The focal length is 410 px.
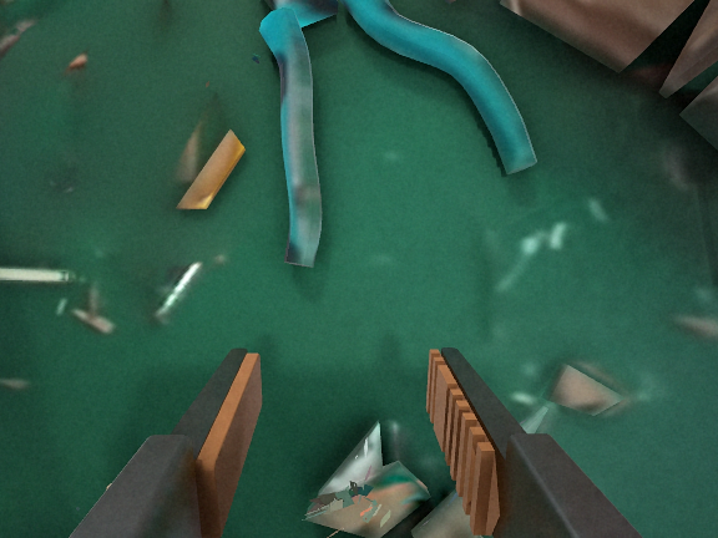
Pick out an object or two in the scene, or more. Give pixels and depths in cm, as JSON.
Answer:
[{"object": "scrap", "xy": [363, 458], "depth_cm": 15.6}]

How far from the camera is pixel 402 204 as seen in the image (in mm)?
173

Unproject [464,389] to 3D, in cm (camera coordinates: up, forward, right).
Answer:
(-2.4, 8.3, 2.1)

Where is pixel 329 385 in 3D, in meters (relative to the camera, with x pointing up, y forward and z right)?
(-0.047, 0.165, -0.012)

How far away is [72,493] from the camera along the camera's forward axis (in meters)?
0.15

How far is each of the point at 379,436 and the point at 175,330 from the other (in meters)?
0.09

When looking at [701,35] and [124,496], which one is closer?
[124,496]

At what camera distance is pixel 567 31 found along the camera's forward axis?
178 millimetres

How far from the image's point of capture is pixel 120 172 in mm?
168

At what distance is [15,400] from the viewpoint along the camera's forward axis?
0.16m

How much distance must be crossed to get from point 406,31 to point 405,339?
124mm

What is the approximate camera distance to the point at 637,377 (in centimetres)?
17.2

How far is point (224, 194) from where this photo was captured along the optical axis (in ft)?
0.56

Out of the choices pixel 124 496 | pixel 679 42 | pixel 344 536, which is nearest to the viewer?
pixel 124 496

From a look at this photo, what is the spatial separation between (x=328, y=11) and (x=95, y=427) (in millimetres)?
196

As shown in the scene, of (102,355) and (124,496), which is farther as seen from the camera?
(102,355)

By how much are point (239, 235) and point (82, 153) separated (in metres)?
0.08

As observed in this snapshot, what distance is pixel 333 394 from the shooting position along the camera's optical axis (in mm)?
165
